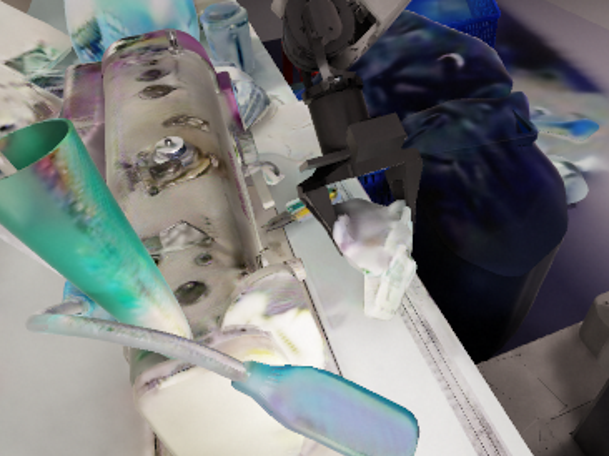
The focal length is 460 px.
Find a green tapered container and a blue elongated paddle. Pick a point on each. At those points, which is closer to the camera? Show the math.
Green tapered container: pixel (89, 227), depth ≈ 16.0 cm
Blue elongated paddle: pixel (351, 433), depth ≈ 19.1 cm
Compare the depths: 16.0 < 19.1
Closer to the camera: green tapered container
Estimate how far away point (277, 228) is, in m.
0.61
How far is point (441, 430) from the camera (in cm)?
41.0
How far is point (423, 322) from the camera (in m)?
0.49
